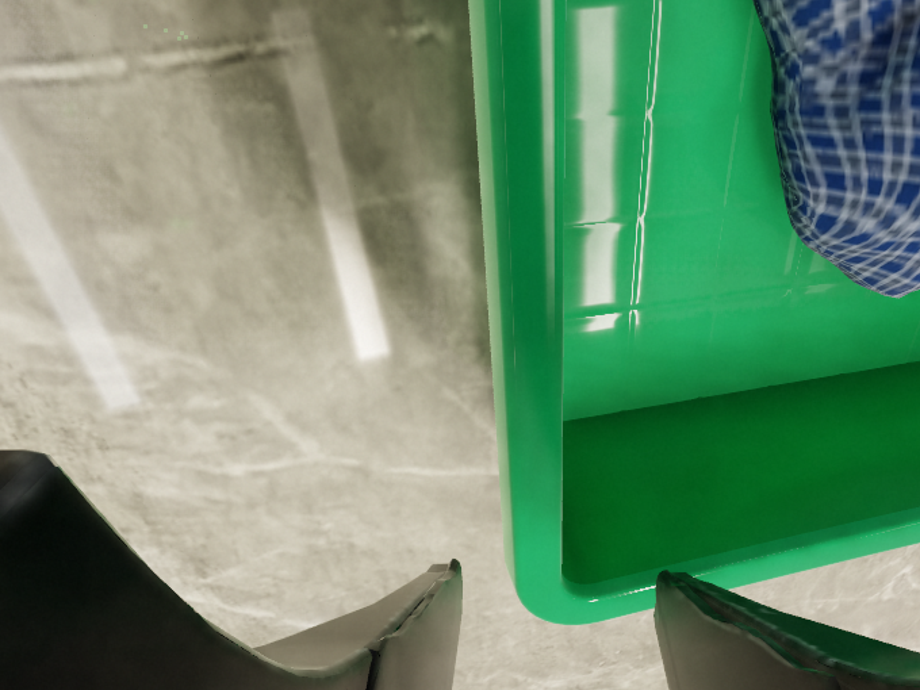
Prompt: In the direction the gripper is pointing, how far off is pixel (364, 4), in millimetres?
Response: 69

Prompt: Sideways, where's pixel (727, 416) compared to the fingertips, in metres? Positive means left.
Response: -0.057

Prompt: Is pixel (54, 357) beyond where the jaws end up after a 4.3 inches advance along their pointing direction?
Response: No

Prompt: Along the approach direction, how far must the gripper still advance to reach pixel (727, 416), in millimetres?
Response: 78

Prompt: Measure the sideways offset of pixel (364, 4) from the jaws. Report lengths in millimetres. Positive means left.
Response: +40

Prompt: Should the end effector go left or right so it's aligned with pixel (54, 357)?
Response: left

